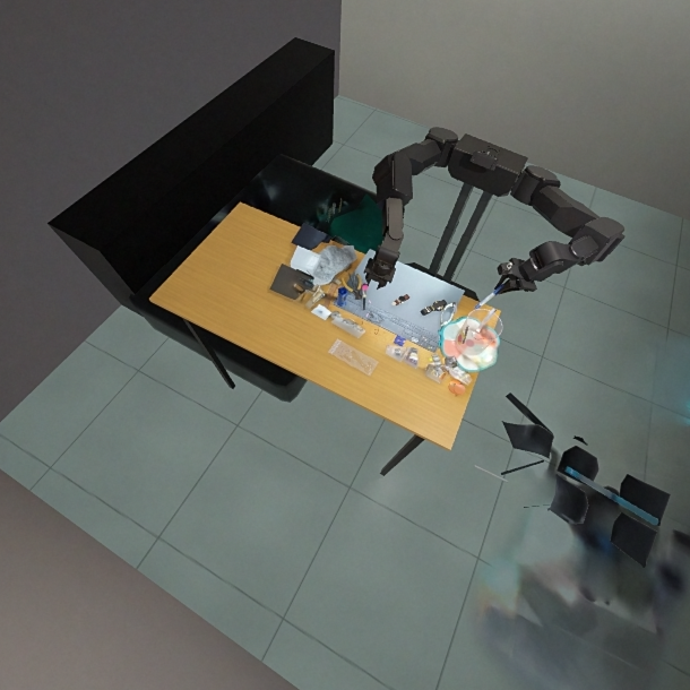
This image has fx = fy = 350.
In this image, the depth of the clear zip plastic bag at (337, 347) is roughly 1.29 meters.
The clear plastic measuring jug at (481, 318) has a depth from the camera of 1.27 meters.
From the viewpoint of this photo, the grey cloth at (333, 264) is 1.46 meters away.
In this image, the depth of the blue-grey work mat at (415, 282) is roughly 1.45 meters.
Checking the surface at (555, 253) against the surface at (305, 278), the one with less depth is the surface at (555, 253).
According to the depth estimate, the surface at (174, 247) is 2.29 meters from the camera.
